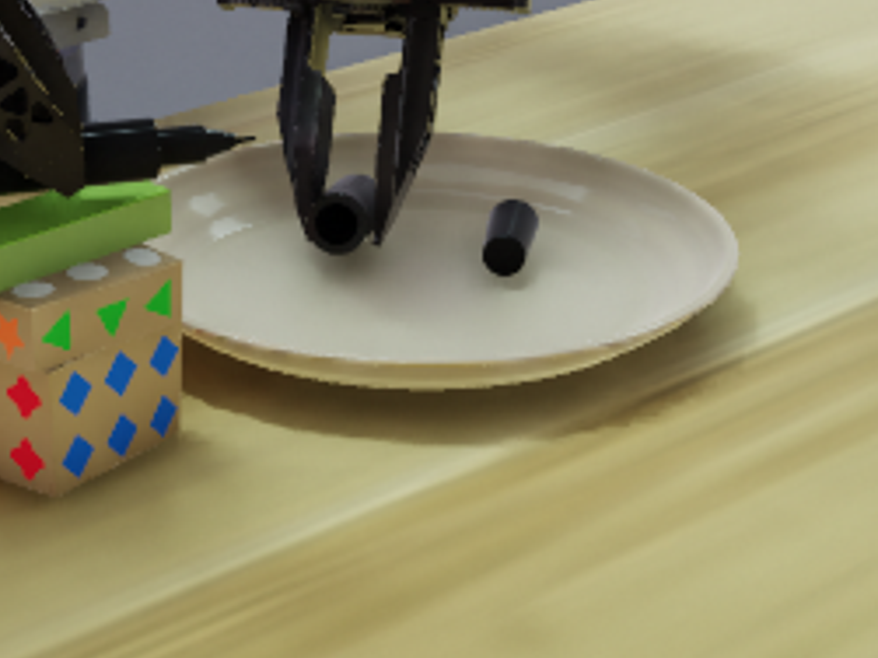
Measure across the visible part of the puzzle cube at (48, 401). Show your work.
Real size ≈ 5.8 cm
Endpoints: (39, 277), (55, 496)
Size in pixels = √((55 − 39)² + (496 − 277)²) = 220 px
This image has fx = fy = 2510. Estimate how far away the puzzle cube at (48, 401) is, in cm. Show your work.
Distance from the camera = focal length × real size ÷ size in pixels = 2510 × 5.8 ÷ 220 = 66.2 cm
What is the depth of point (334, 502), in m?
0.66
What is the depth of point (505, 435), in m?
0.70
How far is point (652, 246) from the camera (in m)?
0.80
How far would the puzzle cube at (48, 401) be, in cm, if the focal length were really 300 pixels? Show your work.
Distance from the camera = focal length × real size ÷ size in pixels = 300 × 5.8 ÷ 220 = 7.9 cm
